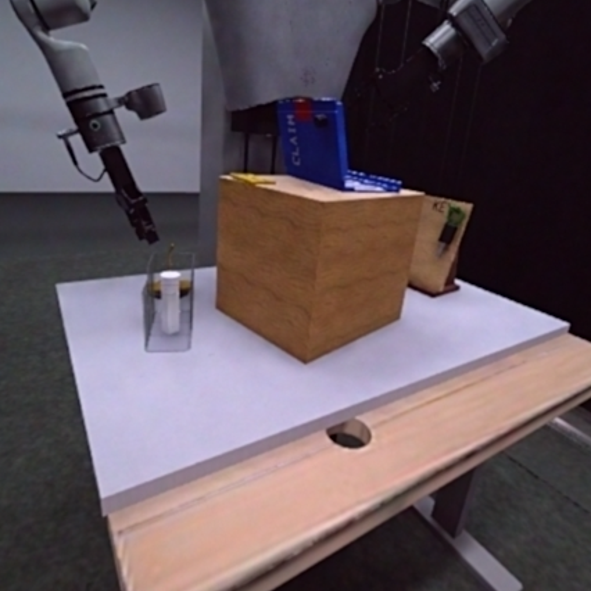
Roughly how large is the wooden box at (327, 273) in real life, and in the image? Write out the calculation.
Real size ≈ 31.3 cm
Edge pixels: (216, 261), (407, 283)
Apparent size = √((407 − 216)² + (283 − 261)²) = 192 px
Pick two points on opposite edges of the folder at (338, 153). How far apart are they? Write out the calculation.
Real size ≈ 11.3 cm
Edge pixels: (338, 104), (338, 191)
Apparent size = 191 − 104 = 87 px
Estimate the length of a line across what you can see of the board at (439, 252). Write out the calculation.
Real size ≈ 20.4 cm
Edge pixels: (431, 298), (450, 200)
Apparent size = √((450 − 431)² + (298 − 200)²) = 100 px
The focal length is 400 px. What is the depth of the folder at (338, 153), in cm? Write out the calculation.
Distance from the camera = focal length × real size / apparent size = 400 × 11.3 / 87 = 52.0 cm
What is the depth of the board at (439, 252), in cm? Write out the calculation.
Distance from the camera = focal length × real size / apparent size = 400 × 20.4 / 100 = 81.6 cm
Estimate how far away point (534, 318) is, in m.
0.752
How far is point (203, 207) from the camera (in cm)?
105.3
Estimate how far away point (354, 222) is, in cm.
51.1
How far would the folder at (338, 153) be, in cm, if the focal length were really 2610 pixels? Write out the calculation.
Distance from the camera = focal length × real size / apparent size = 2610 × 11.3 / 87 = 339.0 cm
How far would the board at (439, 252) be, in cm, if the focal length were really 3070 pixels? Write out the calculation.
Distance from the camera = focal length × real size / apparent size = 3070 × 20.4 / 100 = 626.3 cm
